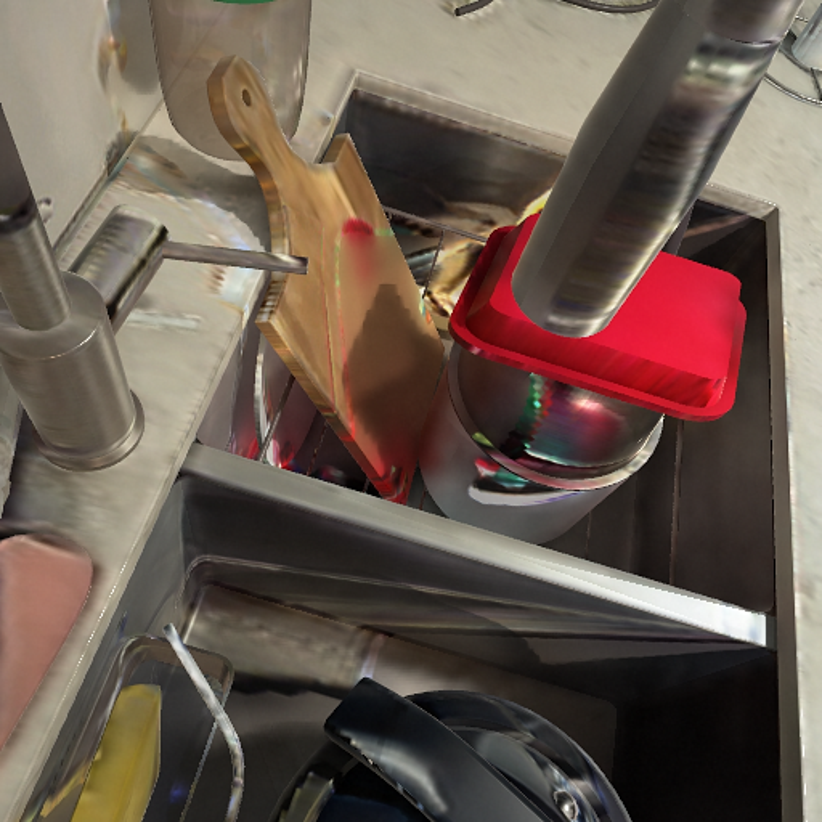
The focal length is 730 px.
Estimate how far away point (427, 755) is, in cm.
38.8
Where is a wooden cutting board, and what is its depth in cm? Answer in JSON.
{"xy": [370, 292], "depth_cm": 62.7}
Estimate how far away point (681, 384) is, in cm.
49.3
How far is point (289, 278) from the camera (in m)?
0.509
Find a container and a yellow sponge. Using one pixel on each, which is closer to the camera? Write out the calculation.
Container: pixel (506, 511), depth ≈ 62.8 cm
Yellow sponge: pixel (129, 728), depth ≈ 38.7 cm
Comparison: 38.7 < 62.8
Closer: yellow sponge
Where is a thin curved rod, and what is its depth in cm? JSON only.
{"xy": [215, 710], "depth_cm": 40.0}
